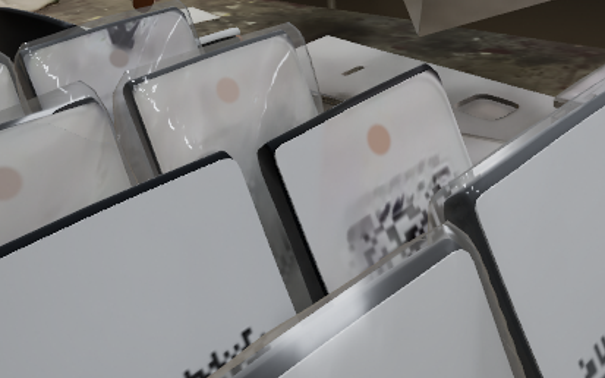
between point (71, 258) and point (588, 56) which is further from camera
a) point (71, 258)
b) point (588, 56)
b

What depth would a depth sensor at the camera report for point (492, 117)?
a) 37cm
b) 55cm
b

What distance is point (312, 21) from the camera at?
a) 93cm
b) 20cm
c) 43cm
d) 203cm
a

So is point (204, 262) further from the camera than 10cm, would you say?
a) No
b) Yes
b

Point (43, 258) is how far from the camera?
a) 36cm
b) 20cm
b

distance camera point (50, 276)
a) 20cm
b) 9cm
a

